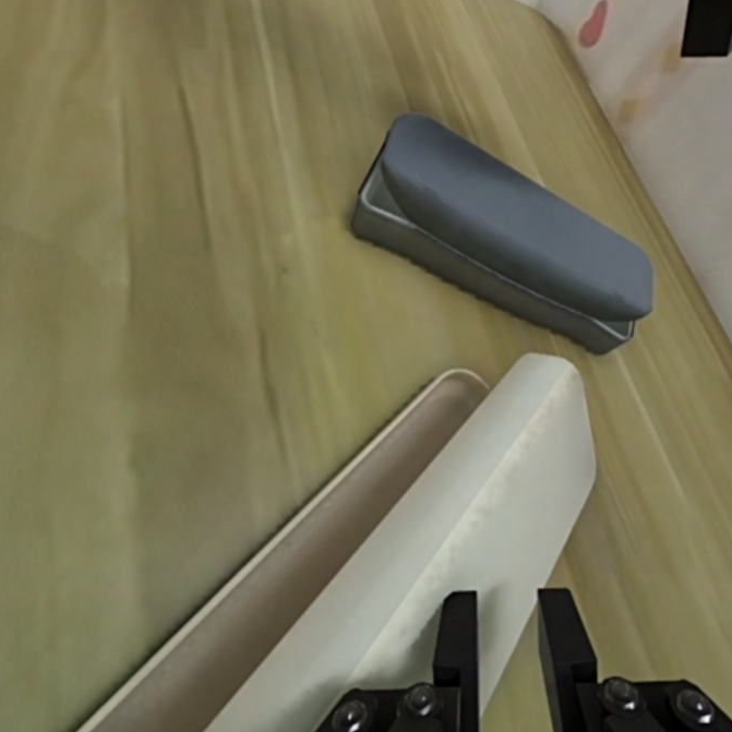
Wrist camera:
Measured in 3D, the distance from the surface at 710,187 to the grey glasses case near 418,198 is eleven inches.
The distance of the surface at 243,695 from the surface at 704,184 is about sixteen inches.
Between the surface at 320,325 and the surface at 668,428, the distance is eight inches.
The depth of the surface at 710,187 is ten inches.
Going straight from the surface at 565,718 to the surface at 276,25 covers thirteen inches.
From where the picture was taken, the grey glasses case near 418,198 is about seven inches away.
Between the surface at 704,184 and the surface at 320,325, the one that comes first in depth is the surface at 320,325.
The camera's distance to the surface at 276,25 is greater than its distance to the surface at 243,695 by seven inches.
